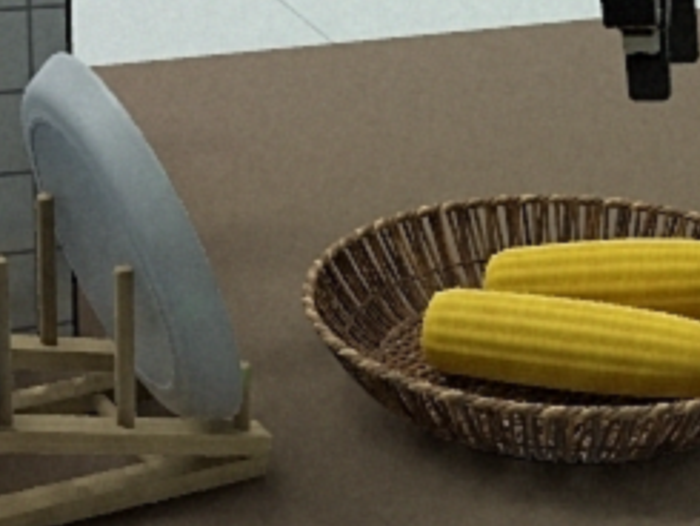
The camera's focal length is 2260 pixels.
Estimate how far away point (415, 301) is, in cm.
123.6
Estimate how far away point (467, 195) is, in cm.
142.3
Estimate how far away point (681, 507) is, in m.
1.057
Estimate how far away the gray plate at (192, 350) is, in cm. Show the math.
Actual span ≈ 17.8 cm
Edges: (43, 67), (219, 419)
Span in the image = √((219 - 43)² + (419 - 67)²) = 394 px
Depth = focal length · actual span / span in the image = 2260 · 17.8 / 394 = 102.1 cm
